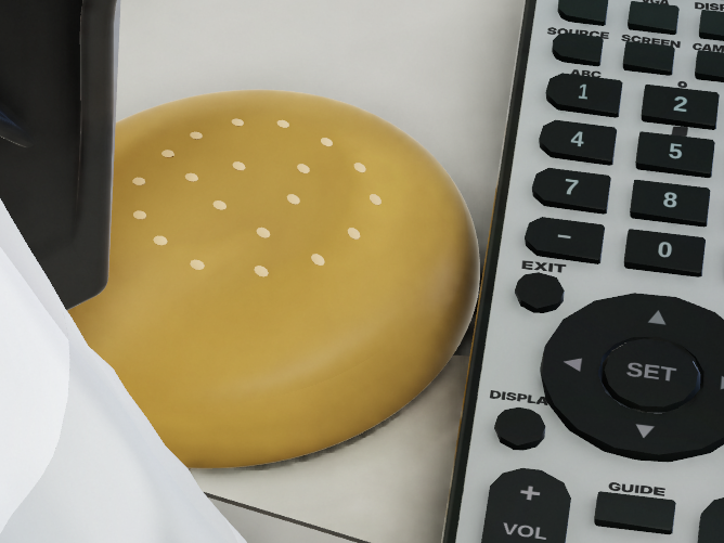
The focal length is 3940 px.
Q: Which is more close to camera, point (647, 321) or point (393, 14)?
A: Point (647, 321).
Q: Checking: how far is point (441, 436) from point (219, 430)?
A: 0.032 m.
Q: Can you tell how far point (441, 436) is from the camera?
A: 0.556 m.
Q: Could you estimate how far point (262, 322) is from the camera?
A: 0.551 m.
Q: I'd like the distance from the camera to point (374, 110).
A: 0.605 m.
